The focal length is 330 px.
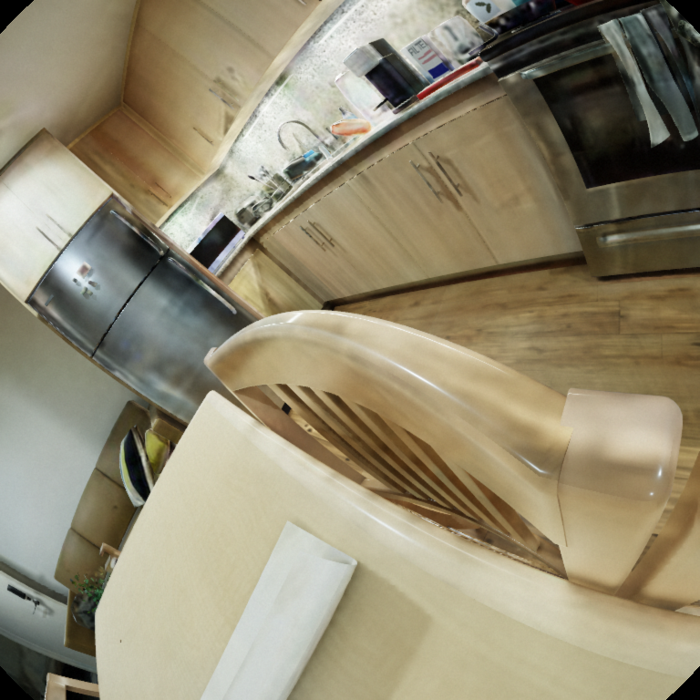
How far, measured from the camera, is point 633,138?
1.614ft

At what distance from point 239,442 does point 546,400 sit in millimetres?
425

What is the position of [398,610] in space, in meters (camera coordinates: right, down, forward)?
(0.029, 0.154, 0.148)

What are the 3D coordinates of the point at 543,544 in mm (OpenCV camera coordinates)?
(226, 227, 284)

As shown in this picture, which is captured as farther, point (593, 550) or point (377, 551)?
point (377, 551)

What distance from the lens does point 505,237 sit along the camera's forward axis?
114.7 centimetres

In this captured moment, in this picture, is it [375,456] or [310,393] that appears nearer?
[310,393]

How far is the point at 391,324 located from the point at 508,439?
0.075 m

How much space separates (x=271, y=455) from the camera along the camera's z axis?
0.348 metres

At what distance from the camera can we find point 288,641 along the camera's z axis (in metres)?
0.128

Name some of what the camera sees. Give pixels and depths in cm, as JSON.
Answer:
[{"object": "chair", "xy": [484, 468], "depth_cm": 9.8}, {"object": "white paper", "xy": [272, 665], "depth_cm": 11.8}]

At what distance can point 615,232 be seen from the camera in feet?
2.501

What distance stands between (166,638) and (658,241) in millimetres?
1489

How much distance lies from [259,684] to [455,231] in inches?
56.47

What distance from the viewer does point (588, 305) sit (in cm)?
96.3

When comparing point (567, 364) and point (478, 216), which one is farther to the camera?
point (478, 216)

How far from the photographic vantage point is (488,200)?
104.0 cm

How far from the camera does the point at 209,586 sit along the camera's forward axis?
0.887ft
